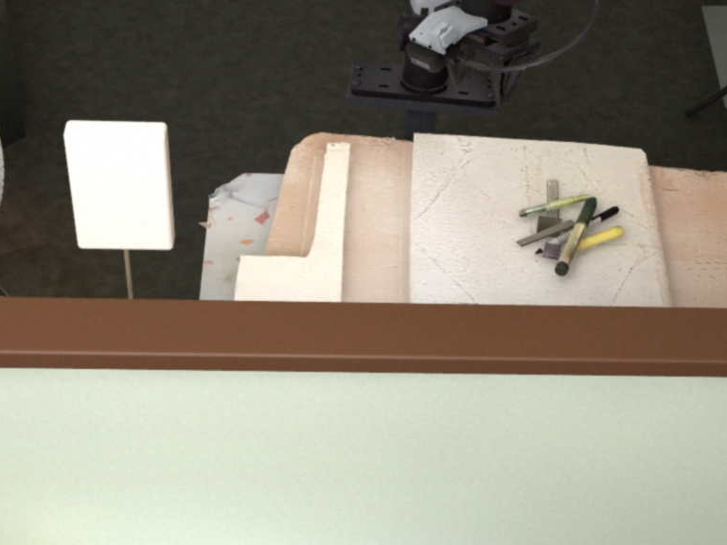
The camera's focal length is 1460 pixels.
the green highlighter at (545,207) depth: 175 cm
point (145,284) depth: 266 cm
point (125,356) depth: 115 cm
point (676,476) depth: 128 cm
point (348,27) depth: 331 cm
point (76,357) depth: 115 cm
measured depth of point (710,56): 328 cm
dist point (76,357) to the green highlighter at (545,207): 76 cm
